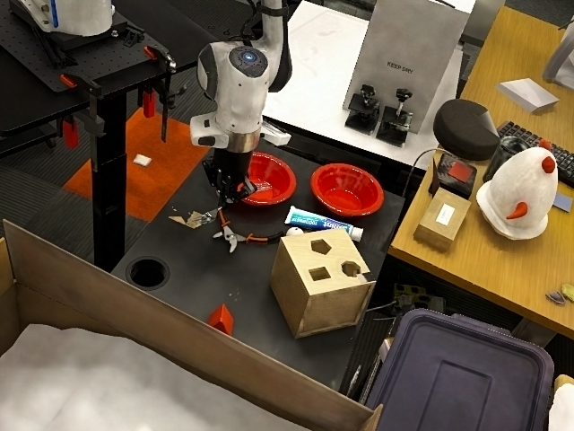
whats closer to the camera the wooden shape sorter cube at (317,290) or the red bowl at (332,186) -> Looks like the wooden shape sorter cube.
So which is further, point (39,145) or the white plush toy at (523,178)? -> It would be point (39,145).
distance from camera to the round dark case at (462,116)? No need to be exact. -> About 1.7 m from the camera.
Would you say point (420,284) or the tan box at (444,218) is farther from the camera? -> Point (420,284), I'd say.
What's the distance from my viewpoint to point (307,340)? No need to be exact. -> It's 1.2 m away.
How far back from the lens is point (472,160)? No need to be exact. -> Roughly 1.7 m.
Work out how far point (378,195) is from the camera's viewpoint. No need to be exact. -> Point (378,195) sits about 1.5 m away.
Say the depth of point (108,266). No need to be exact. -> It's roughly 1.9 m from the lens.
